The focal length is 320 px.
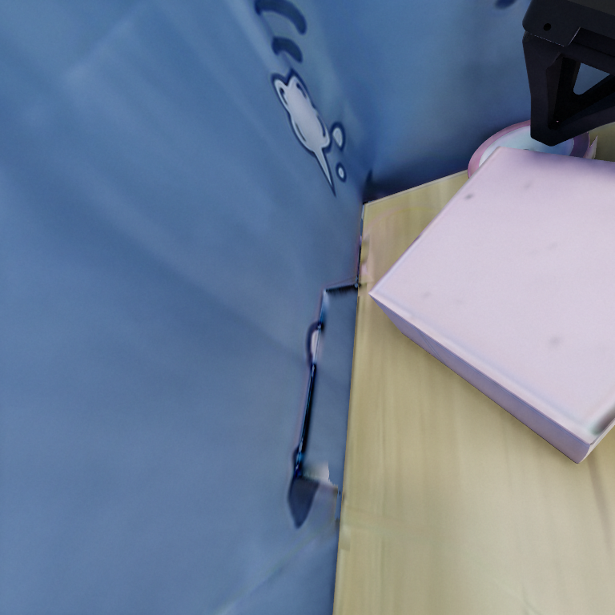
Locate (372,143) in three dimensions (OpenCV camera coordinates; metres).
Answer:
(0.065, -0.162, 0.319)

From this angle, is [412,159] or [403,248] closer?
[403,248]

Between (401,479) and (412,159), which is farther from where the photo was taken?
(412,159)

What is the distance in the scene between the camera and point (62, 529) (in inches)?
3.64

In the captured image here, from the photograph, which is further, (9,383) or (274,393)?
(274,393)

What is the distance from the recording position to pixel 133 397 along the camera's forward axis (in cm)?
11.3

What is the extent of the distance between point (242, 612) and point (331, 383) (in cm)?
13.1

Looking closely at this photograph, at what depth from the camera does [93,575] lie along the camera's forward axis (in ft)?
0.323

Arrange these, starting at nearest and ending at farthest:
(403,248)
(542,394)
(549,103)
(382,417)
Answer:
1. (542,394)
2. (549,103)
3. (382,417)
4. (403,248)

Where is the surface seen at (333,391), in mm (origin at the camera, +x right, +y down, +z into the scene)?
(19, 63, 238)

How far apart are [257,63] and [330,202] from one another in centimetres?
10.9

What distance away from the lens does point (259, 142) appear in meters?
0.198

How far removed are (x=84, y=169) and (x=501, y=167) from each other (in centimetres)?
21.1

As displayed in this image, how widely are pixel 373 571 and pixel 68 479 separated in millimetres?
180

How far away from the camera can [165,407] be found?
4.82 inches

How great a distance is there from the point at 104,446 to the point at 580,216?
220 mm

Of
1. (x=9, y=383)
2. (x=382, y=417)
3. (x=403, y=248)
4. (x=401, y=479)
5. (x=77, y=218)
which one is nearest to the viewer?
(x=9, y=383)

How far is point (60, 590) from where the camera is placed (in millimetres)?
91

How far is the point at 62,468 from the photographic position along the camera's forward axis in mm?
94

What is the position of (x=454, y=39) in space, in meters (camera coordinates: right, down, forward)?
(0.101, -0.183, 0.220)

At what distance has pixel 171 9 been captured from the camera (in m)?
0.155

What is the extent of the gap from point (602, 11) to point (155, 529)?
0.226m

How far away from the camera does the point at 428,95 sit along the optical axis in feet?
0.868
